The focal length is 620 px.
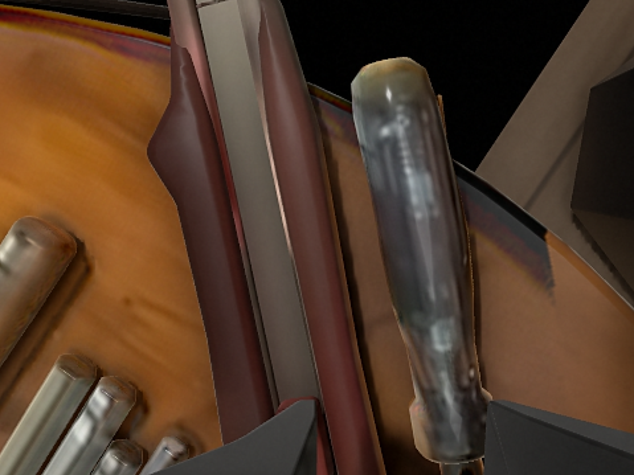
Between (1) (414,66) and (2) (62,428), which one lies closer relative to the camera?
(1) (414,66)

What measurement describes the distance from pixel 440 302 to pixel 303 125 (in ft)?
0.145

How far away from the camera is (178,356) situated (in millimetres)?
148

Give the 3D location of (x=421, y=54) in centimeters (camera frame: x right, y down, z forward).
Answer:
(8.4, -14.7, 49.4)

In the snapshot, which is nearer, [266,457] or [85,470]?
[266,457]

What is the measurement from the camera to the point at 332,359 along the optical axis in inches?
5.04

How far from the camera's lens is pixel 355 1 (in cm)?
49.7

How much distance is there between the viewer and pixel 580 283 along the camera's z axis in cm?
13.4

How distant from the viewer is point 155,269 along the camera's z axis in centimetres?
14.7

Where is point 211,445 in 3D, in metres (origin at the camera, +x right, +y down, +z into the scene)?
(-0.025, 0.049, 0.149)

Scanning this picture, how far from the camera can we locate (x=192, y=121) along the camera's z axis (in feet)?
0.420

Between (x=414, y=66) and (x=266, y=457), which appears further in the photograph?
(x=414, y=66)

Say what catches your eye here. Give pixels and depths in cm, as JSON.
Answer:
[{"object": "clear screwdriver", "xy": [455, 409], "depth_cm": 12.5}, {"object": "red utility knife", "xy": [252, 285], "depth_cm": 13.3}]

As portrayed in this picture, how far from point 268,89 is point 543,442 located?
0.084 metres

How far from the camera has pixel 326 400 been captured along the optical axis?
130 millimetres

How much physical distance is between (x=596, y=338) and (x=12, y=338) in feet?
0.423

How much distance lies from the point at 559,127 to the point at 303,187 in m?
0.419

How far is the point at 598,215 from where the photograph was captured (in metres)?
0.394
